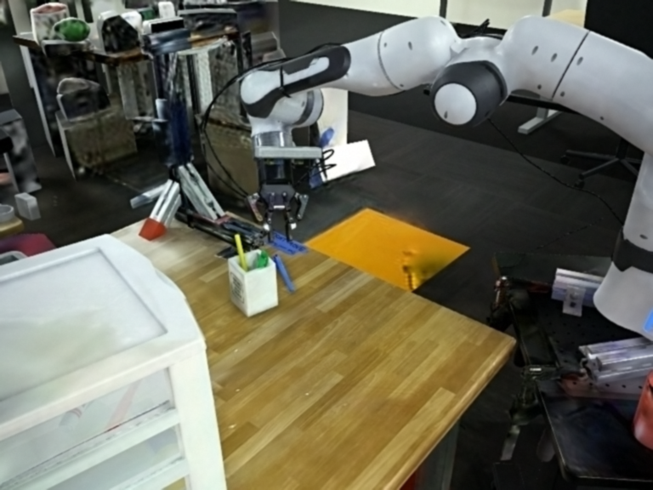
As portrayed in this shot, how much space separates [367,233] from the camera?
9.570ft

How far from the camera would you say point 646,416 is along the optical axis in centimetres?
82.2

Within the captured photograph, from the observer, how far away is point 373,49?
1.008m

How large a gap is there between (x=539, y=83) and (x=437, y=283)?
5.625 ft

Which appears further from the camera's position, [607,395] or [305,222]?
[305,222]

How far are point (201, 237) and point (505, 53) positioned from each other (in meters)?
0.787

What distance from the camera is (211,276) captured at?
1231mm

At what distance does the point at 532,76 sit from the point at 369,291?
511 millimetres

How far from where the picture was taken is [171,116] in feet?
4.234

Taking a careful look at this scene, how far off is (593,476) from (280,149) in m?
0.774

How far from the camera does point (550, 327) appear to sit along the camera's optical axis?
3.451 feet

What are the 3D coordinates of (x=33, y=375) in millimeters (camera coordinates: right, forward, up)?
(-273, 547, -122)

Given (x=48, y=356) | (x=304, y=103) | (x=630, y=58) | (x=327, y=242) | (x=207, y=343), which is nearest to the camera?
(x=48, y=356)

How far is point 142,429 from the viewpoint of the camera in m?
0.586

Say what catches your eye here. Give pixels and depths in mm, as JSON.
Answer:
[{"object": "white pen cup", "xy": [262, 285], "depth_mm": 1096}]

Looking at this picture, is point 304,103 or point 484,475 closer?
point 304,103

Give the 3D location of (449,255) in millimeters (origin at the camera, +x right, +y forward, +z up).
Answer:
(573, 2737, -50)

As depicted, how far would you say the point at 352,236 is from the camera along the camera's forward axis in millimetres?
2888
